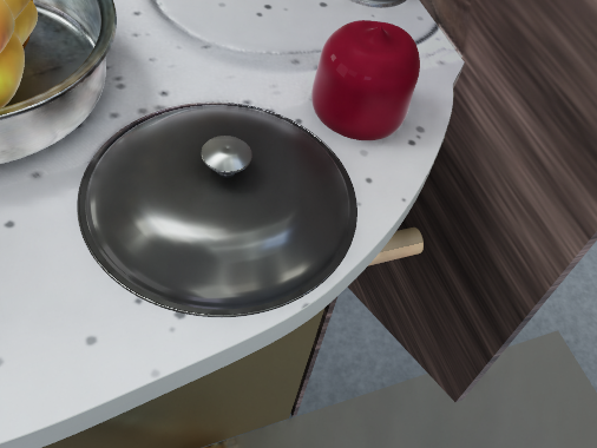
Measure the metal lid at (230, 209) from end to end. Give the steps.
True span ≈ 9.3 cm
Opposite edges: (76, 209), (357, 209)
Span in pixels = 357 − 76 = 281 px
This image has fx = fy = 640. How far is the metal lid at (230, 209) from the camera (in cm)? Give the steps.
Depth = focal length × true span / span in pixels = 640 × 9.3 / 281 = 21.2 cm
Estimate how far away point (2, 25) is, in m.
0.194
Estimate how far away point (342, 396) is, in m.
0.771
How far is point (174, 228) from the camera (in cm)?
19.7
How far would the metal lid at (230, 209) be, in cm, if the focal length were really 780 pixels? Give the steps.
Depth = focal length × true span / span in pixels = 780 × 9.3 / 281 = 25.8 cm
